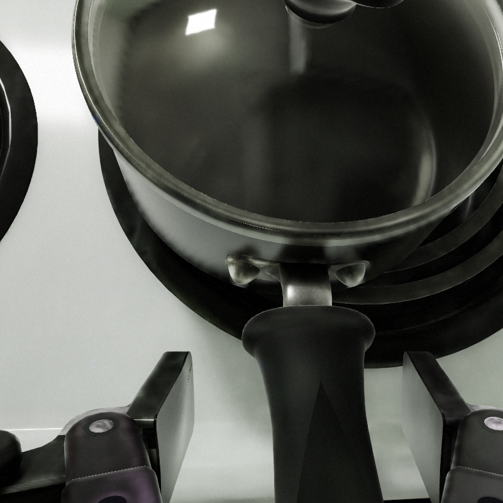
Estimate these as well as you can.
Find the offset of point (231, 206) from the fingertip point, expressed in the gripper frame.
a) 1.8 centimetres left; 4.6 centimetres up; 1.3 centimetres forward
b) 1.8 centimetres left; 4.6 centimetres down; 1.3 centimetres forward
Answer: a)
